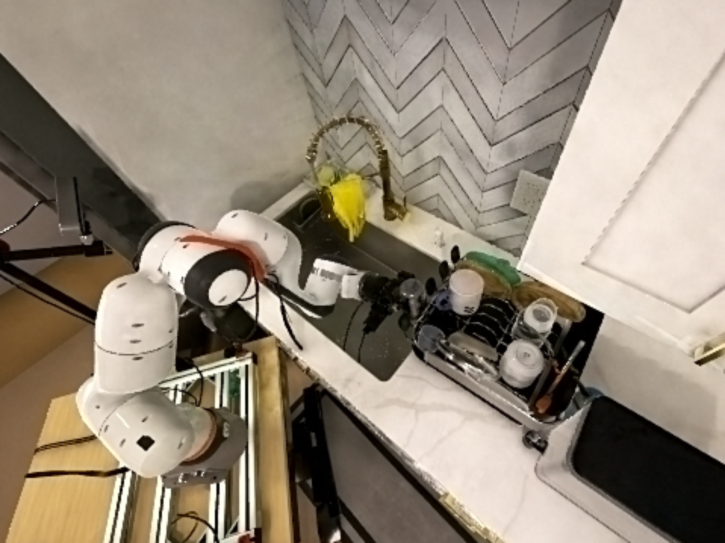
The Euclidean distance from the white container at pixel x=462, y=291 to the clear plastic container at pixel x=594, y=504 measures 0.452 m.
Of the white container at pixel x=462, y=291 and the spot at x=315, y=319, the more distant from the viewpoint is the spot at x=315, y=319.
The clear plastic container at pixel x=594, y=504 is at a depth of 0.519 m.
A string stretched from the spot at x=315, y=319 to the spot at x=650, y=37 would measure 1.136 m.
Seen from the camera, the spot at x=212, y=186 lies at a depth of 1.076 m.
